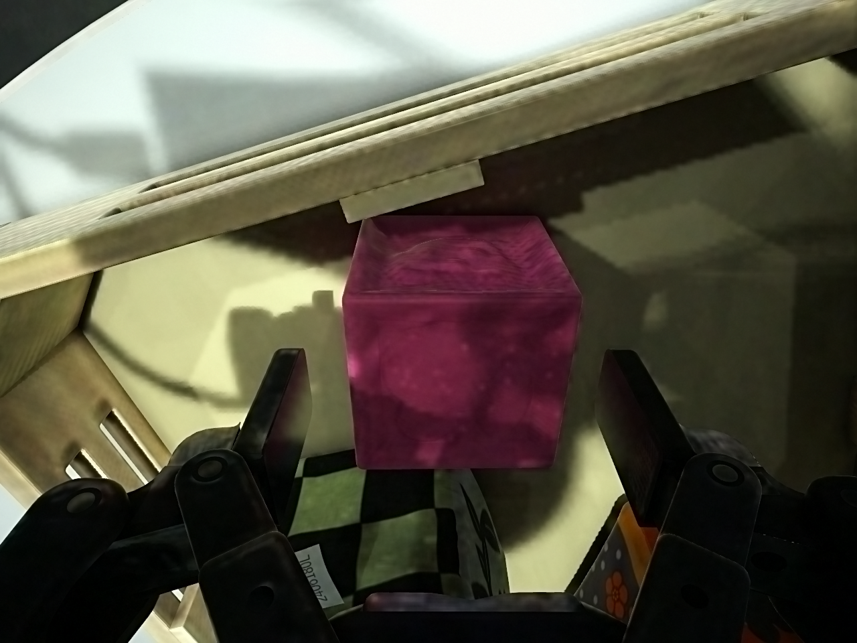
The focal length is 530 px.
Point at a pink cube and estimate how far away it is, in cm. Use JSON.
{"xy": [468, 306], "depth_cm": 11.9}
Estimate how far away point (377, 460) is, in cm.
14.2
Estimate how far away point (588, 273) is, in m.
0.17
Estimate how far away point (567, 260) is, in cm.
17.1
